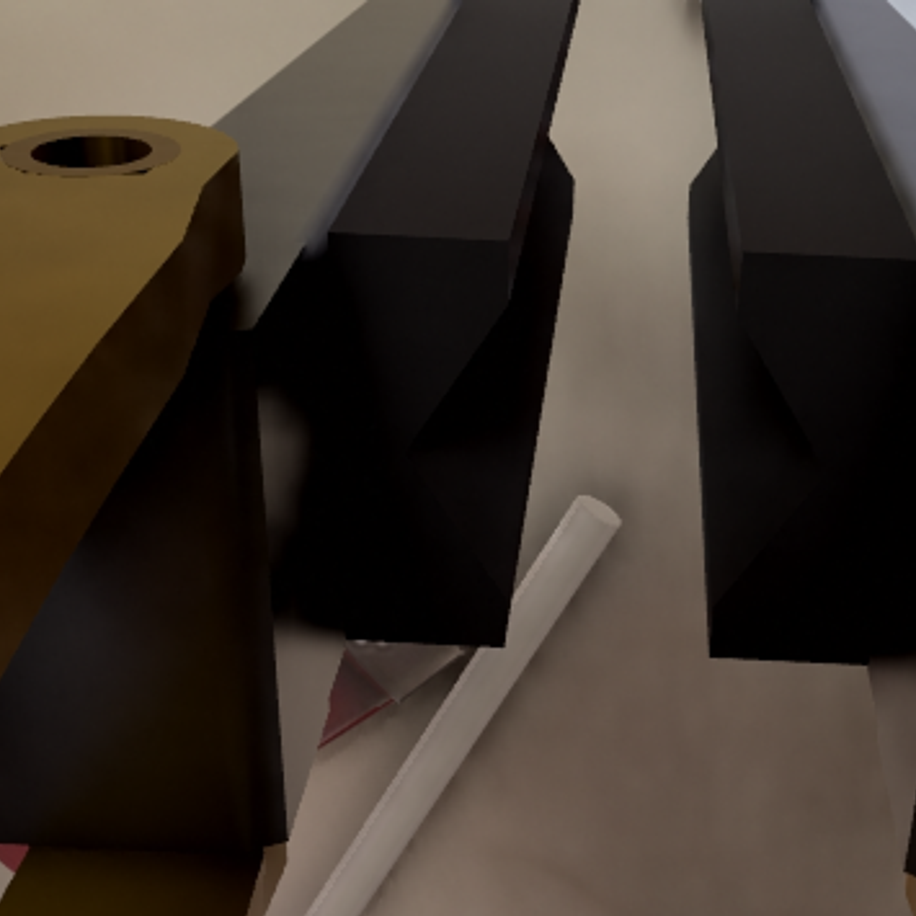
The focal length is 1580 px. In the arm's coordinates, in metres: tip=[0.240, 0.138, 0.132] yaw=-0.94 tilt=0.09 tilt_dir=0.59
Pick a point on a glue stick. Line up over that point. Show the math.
Glue stick: at (568, 543)
Where the gripper would land: (639, 11)
Gap right in the picture ≈ -0.006 m
Gap up in the picture ≈ -0.069 m
Picture right, in the arm's axes = (cos(yaw), sin(yaw)) = (cos(-0.94), sin(-0.94)) = (0.590, -0.808)
Picture up, in the arm's axes = (-sin(yaw), cos(yaw)) = (0.808, 0.590)
Move = gap right × picture right + gap up × picture up = -0.006 × (0.590, -0.808) + (-0.069) × (0.808, 0.590) = (-0.059, -0.036) m
New position = tip + move = (0.240, 0.138) + (-0.059, -0.036) = (0.181, 0.102) m
Distance to move = √((-0.059)² + (-0.036)²) = 0.069 m
Lined up to begin with (within 0.02 m)? 0.069 ≥ 0.02, so no
